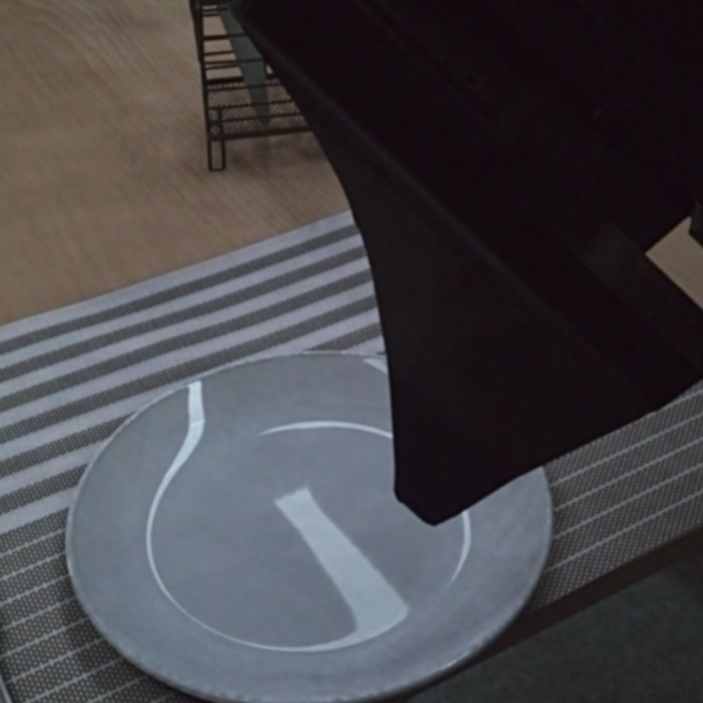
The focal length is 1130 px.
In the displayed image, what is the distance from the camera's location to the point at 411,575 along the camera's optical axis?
1.530 ft

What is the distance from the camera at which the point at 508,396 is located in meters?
0.214

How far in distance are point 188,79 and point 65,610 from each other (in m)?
0.498

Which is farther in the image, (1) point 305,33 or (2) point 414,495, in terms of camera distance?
(2) point 414,495

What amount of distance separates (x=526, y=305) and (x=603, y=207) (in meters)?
0.099

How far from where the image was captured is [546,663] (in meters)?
1.160

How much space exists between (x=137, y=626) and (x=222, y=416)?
12.8cm

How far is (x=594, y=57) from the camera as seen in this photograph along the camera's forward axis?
193 mm

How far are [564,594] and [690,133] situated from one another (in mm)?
303

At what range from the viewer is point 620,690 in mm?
1133

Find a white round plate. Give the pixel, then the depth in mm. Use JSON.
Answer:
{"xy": [180, 529], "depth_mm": 488}

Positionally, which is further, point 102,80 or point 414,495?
point 102,80

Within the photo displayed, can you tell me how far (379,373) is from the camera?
551mm

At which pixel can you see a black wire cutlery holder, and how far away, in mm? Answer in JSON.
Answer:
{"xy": [214, 1], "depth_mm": 662}

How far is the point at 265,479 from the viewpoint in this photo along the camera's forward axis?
0.511 meters

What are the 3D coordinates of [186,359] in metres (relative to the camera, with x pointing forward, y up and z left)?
(0.587, -0.004, 0.086)

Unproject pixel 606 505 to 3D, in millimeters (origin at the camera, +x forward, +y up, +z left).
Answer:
(500, -68, -112)

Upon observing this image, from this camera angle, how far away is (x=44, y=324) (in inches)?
24.15

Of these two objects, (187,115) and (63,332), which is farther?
(187,115)
